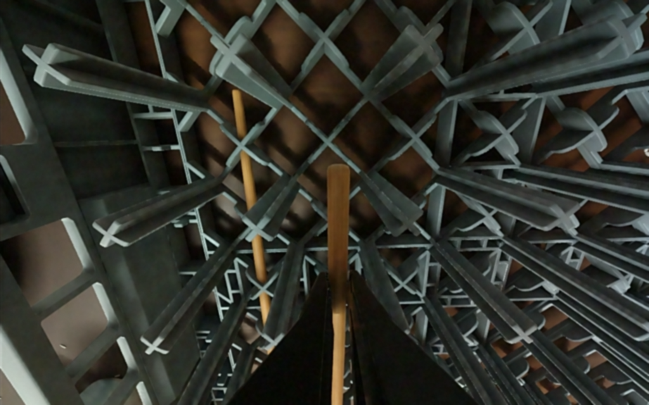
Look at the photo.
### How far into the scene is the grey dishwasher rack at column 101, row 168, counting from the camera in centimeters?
13.1 cm.

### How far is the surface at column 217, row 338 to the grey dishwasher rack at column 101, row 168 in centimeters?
13.1 cm.

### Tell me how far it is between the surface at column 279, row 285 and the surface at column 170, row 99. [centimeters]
10.7 cm.

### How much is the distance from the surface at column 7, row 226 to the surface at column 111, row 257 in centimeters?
4.5 cm.

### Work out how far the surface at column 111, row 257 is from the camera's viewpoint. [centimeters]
12.6 cm.

